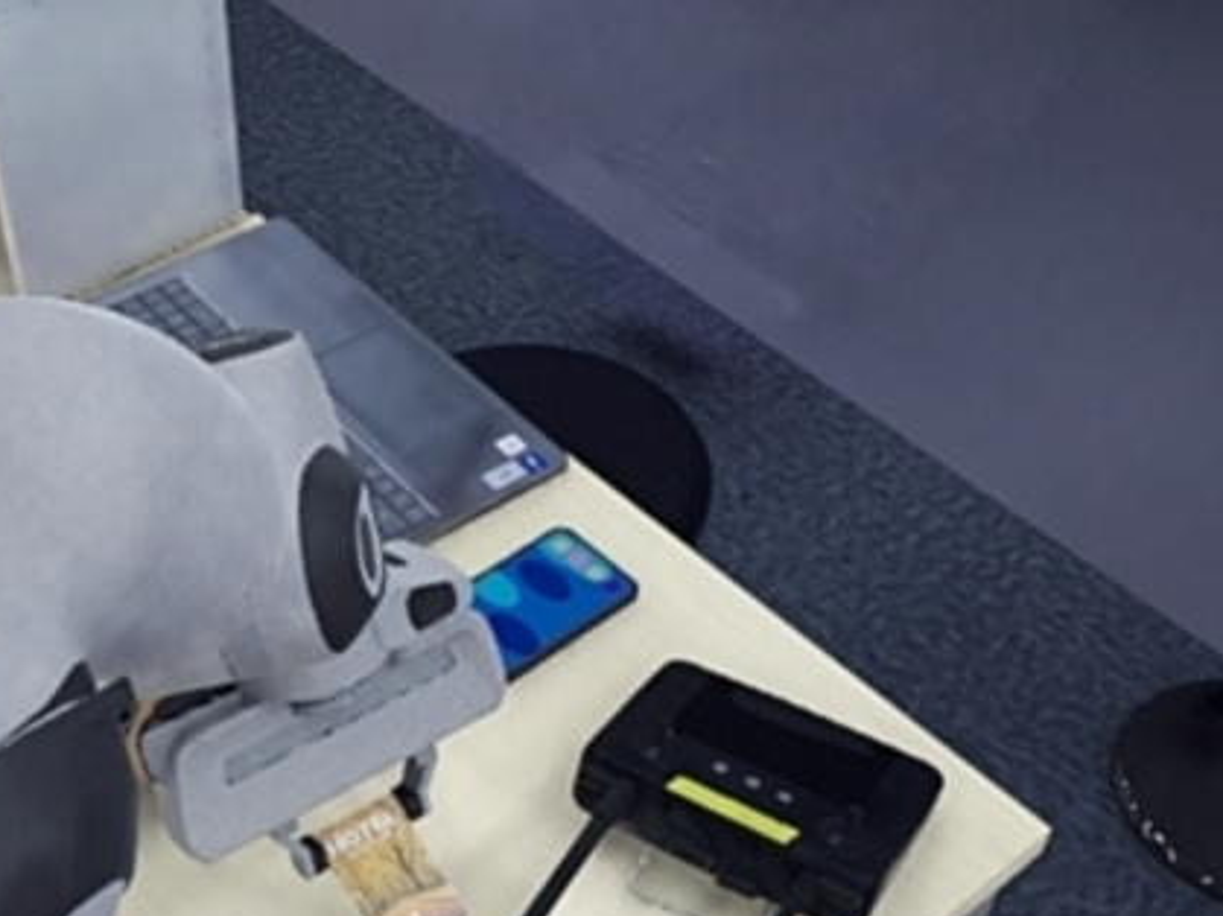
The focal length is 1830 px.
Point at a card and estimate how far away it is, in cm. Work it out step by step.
Location: (383, 899)
Edge pixels: (350, 902), (431, 851)
Span in the image = sqrt((431 - 350)^2 + (902 - 851)^2) = 96 px
True span: about 5.4 cm
Distance from the camera = focal length * true span / span in the image = 1830 * 5.4 / 96 = 102.9 cm
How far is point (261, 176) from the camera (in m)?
2.753
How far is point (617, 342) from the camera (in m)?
2.510
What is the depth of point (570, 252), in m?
2.639
